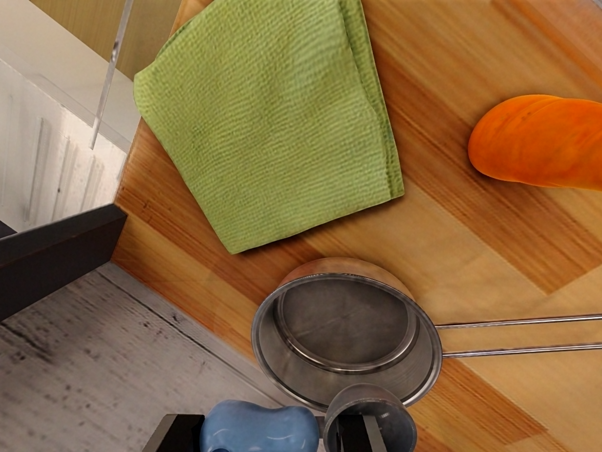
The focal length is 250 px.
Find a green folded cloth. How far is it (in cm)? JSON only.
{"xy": [266, 71], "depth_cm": 10.3}
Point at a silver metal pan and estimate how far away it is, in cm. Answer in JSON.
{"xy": [336, 338], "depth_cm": 16.0}
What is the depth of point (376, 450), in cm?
8.3
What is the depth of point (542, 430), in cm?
15.6
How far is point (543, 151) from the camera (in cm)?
7.1
